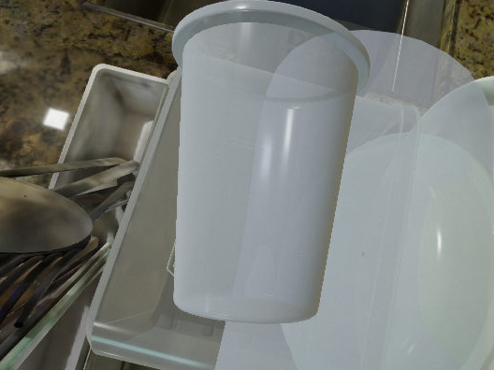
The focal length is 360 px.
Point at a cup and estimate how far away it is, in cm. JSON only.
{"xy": [243, 89], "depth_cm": 10.8}
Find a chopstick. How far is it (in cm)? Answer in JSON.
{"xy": [7, 365], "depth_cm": 13.1}
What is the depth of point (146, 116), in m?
0.300
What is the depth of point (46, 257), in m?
0.128
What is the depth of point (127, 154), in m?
0.291
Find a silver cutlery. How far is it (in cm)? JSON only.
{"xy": [40, 213], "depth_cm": 11.9}
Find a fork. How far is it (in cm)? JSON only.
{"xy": [29, 279], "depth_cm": 10.7}
